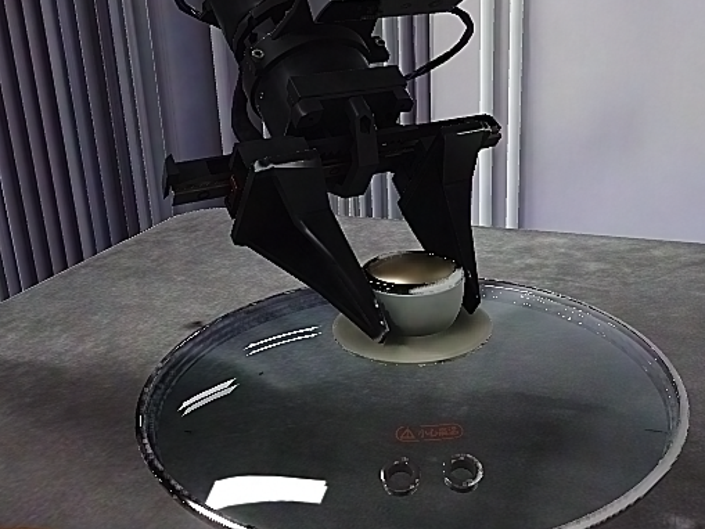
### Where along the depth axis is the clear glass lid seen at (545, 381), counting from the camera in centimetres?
approx. 31.9 cm

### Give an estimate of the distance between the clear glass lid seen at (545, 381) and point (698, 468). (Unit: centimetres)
approx. 13.8 cm

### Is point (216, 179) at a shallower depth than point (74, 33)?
yes

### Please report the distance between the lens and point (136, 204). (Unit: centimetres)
approx. 176.8 cm

